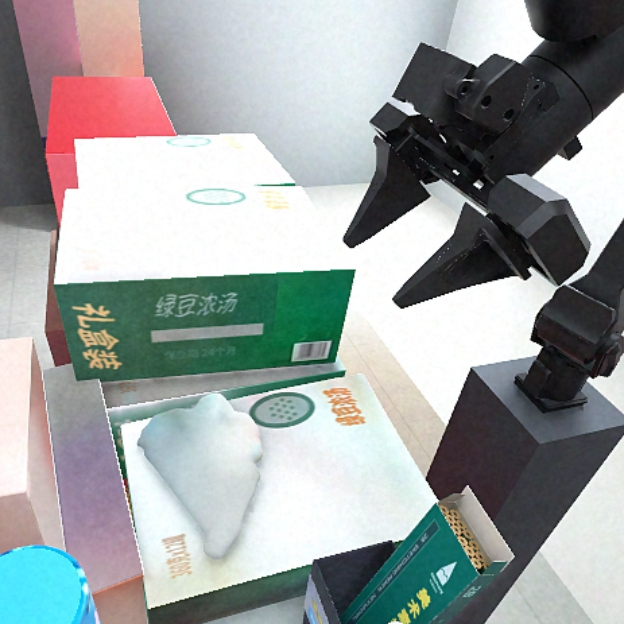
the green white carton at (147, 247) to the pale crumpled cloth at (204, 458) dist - 21.9 centimeters
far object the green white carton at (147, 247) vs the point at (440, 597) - the green white carton at (147, 247)
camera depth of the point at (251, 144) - 82.7 centimeters
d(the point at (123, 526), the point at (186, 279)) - 22.5 centimeters
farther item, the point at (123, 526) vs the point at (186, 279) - the point at (186, 279)
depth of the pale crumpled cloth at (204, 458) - 45.7 centimeters
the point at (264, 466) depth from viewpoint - 48.3 centimeters
